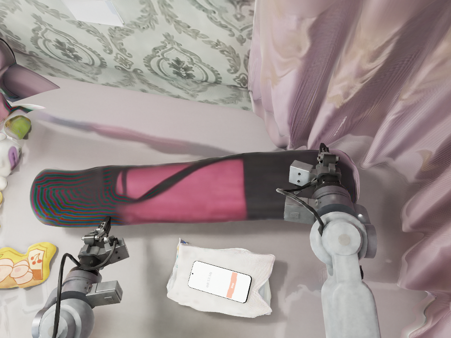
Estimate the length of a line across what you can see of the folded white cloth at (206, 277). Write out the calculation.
True size ≈ 22.8 cm
Endpoints: (176, 273), (262, 285)
Apparent size = sqrt((262 - 176)^2 + (285 - 273)^2) = 87 px
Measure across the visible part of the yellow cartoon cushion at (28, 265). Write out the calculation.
True size ≈ 11.2 cm
Endpoints: (28, 247), (28, 286)
Apparent size = 286 - 247 = 39 px
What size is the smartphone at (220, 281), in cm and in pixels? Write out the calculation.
True size ≈ 16.0 cm
Endpoints: (190, 273), (249, 290)
Apparent size = sqrt((249 - 190)^2 + (290 - 273)^2) = 61 px
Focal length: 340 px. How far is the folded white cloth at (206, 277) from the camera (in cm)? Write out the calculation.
Distance = focal length * true size / apparent size = 340 * 22.8 / 87 = 89.1 cm
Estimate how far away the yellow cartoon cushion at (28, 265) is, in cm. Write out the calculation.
Distance = focal length * true size / apparent size = 340 * 11.2 / 39 = 97.6 cm
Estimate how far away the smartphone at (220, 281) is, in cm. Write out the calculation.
Distance = focal length * true size / apparent size = 340 * 16.0 / 61 = 89.2 cm
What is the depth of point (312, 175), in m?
0.71
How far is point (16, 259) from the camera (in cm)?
102.0
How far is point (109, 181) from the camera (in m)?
0.90
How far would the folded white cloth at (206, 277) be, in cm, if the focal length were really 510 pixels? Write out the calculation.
Distance = focal length * true size / apparent size = 510 * 22.8 / 87 = 133.7 cm
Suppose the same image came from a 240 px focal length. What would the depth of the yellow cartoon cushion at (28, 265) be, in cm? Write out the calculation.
Distance = focal length * true size / apparent size = 240 * 11.2 / 39 = 68.9 cm
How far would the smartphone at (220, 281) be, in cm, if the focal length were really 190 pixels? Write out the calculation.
Distance = focal length * true size / apparent size = 190 * 16.0 / 61 = 49.8 cm
